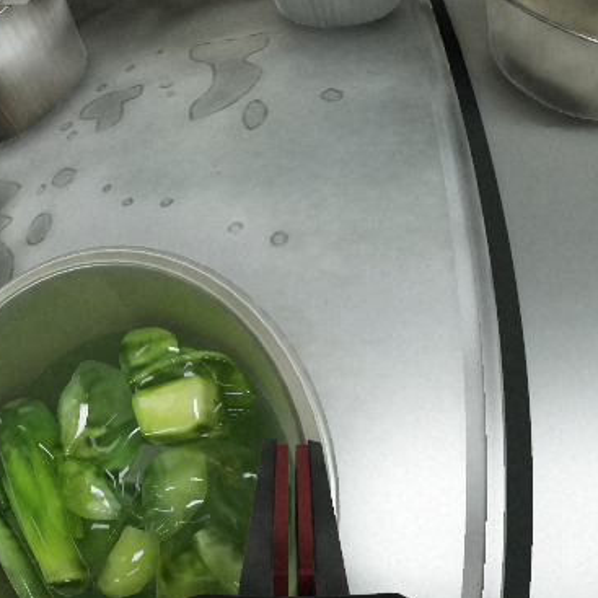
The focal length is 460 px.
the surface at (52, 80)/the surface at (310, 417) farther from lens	The surface at (52, 80).
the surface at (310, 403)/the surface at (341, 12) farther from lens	The surface at (341, 12).
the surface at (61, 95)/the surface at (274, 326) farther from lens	The surface at (61, 95).
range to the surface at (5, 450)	150 mm.
